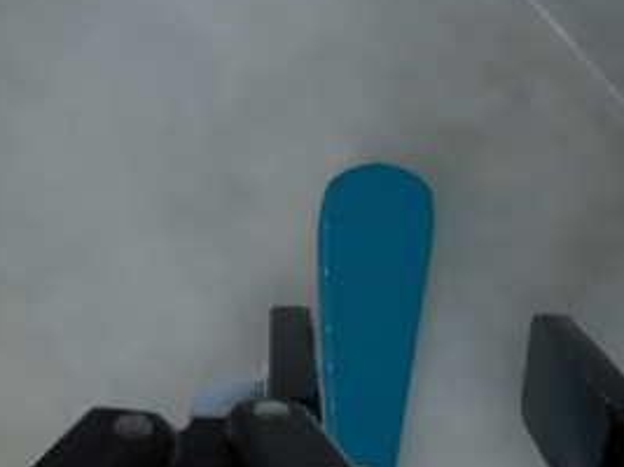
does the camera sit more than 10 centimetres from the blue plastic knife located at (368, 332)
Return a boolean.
true

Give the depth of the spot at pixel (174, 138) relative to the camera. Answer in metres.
0.188 metres from the camera.

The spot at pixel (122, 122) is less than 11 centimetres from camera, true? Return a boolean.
false

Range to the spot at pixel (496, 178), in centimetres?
Its depth is about 19.6 centimetres.

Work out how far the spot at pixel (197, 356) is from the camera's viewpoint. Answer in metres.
0.196 metres from the camera.

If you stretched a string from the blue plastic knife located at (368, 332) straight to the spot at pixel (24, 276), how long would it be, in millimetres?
About 73 millimetres.

